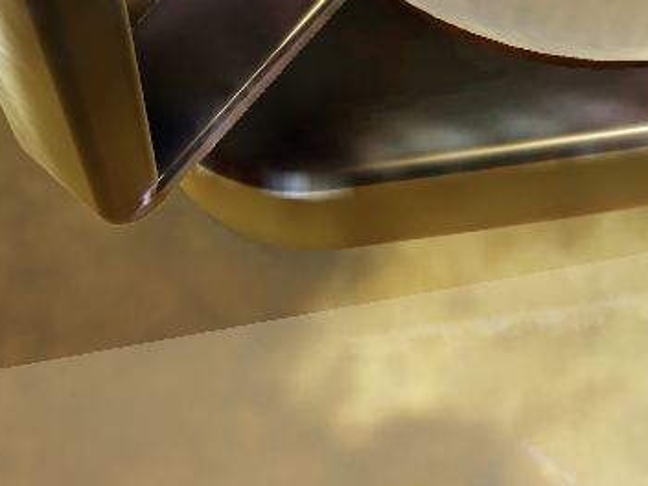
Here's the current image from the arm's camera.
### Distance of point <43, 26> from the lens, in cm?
~11 centimetres

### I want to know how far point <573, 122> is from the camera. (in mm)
~198 millimetres

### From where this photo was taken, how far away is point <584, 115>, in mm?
~198 millimetres

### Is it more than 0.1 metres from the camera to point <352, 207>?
Yes

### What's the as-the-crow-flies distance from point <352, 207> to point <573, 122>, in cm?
~4 centimetres

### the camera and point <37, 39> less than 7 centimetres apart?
No

